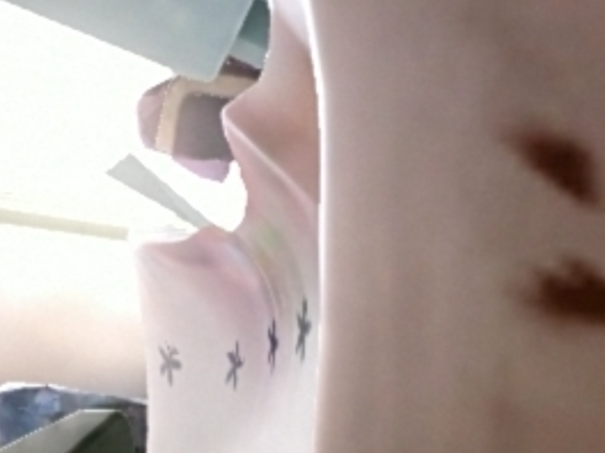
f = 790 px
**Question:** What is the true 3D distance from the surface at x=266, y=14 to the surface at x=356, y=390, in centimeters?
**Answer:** 26.7

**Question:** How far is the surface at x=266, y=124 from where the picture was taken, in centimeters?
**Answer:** 17.4

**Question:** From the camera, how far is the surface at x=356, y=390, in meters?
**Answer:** 0.063

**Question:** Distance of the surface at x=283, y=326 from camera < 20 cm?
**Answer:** No.

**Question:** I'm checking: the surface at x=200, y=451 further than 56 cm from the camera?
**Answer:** No.

